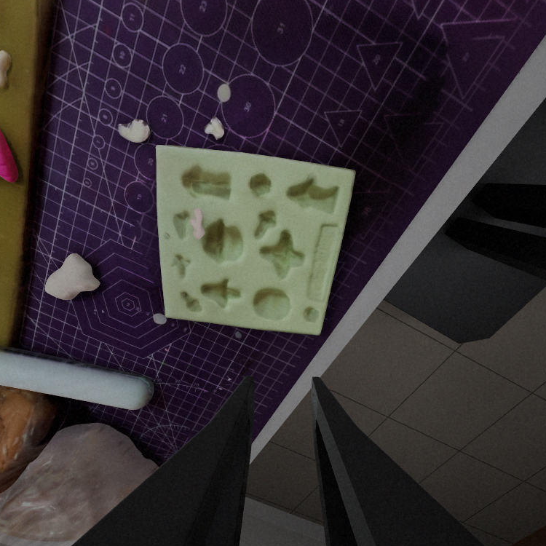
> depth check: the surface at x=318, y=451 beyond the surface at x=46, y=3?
no
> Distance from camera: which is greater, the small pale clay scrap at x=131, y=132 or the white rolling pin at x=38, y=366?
the white rolling pin
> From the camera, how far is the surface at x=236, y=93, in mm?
roughly 143 millimeters
